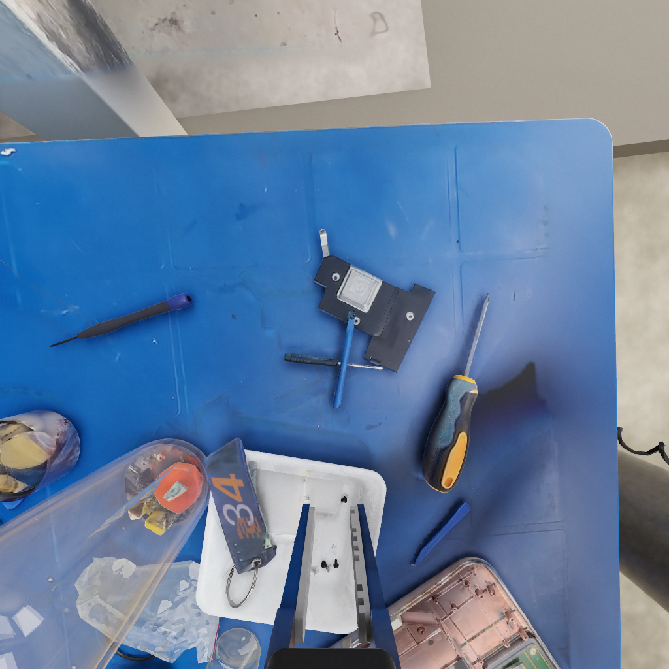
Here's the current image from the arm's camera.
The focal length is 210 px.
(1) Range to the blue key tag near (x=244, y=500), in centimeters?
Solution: I'd estimate 16.1 centimeters.
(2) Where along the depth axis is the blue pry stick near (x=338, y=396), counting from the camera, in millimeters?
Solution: About 172 millimeters.
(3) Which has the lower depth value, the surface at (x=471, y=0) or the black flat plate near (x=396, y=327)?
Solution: Closer: the black flat plate near (x=396, y=327)
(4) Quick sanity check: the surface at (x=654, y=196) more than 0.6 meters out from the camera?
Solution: Yes
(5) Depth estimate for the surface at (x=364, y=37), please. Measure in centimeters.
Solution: 83.6 centimeters.
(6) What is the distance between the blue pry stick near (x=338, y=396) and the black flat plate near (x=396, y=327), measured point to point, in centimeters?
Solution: 7.3 centimeters or so.
